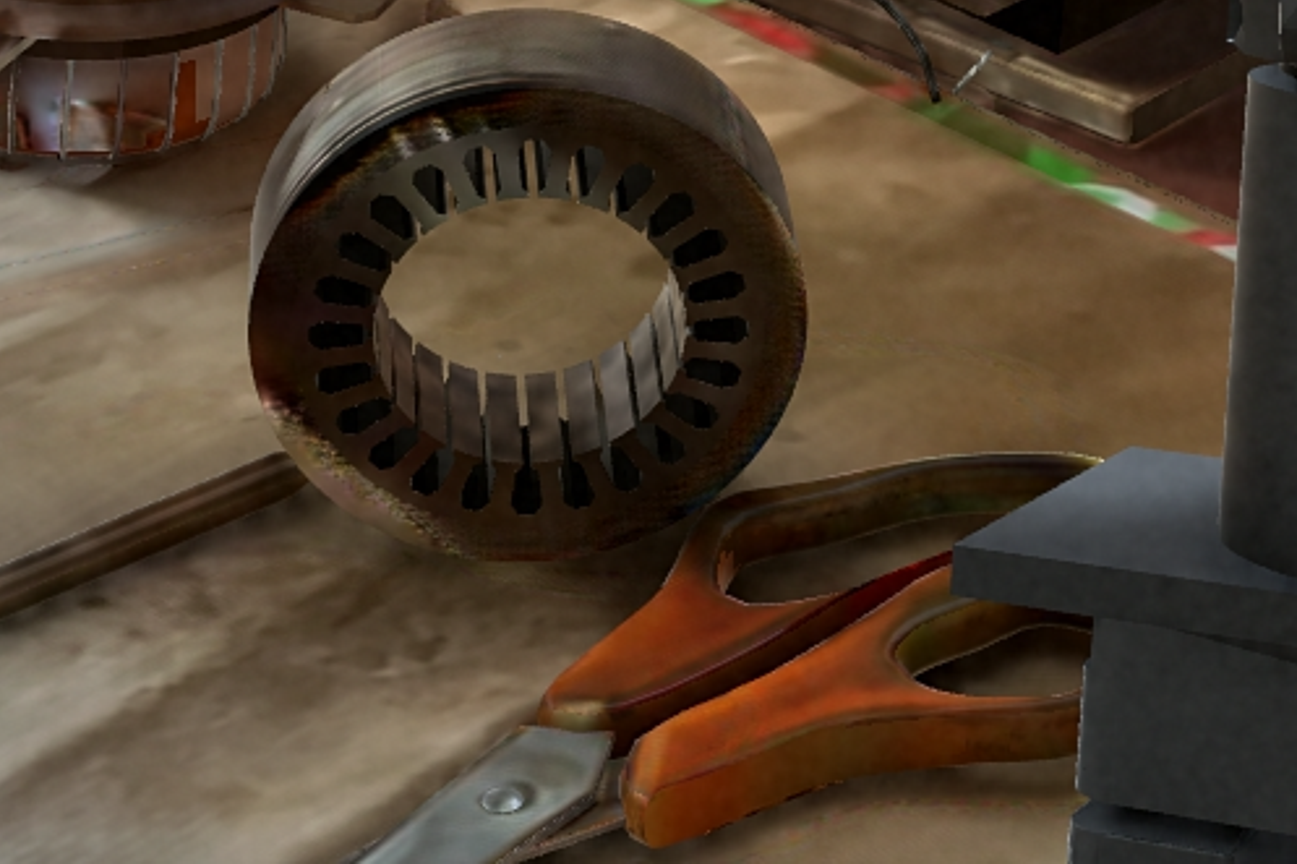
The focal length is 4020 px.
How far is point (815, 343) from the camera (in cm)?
79.4
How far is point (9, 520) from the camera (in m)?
0.72
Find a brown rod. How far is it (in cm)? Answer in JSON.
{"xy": [45, 580], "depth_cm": 69.8}
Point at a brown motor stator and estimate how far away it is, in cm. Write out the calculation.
Location: (382, 181)
Edge pixels: (248, 284), (806, 284)
Size in the image = 806 − 248 = 558 px
Actual size ≈ 9.6 cm
Distance from the camera = focal length × actual size / size in the image = 4020 × 9.6 / 558 = 69.2 cm
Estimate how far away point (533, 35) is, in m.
0.69
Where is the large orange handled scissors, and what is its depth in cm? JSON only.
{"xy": [687, 695], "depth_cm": 67.4}
